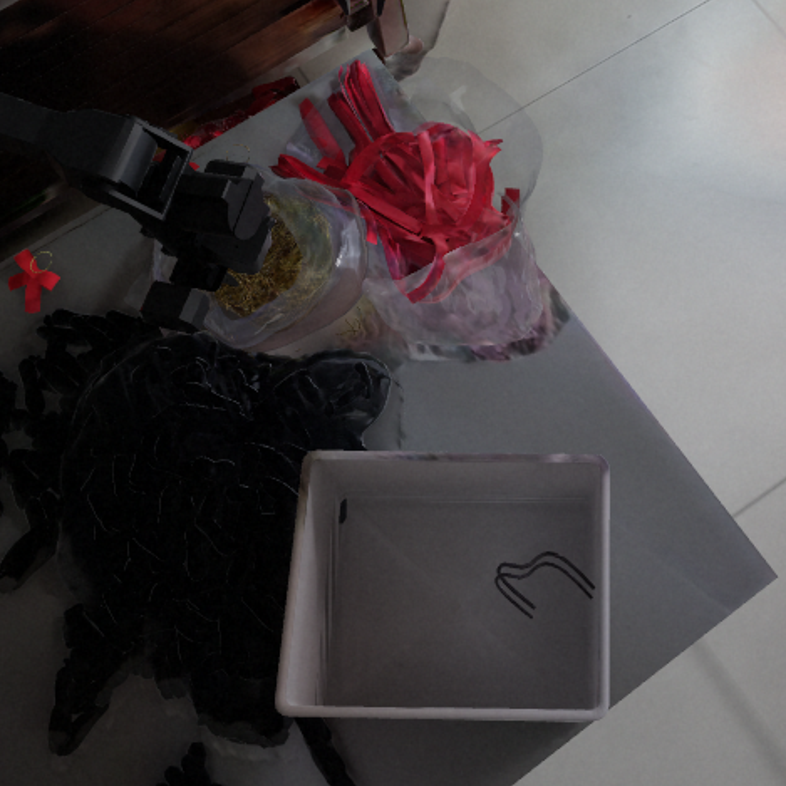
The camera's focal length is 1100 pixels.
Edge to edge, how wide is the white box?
0.281 m
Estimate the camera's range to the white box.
1.133 m
